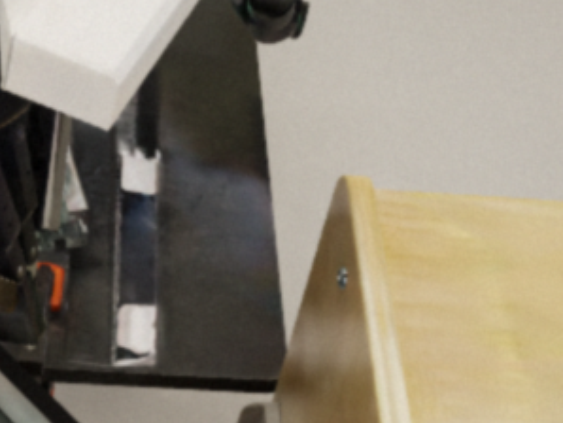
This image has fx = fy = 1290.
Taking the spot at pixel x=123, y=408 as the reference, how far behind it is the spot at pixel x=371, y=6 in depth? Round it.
Approximately 67 centimeters.
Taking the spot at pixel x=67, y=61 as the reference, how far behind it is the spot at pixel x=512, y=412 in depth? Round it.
Approximately 14 centimeters.
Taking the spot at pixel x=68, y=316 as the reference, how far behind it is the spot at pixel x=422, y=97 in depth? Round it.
Approximately 131 centimeters.
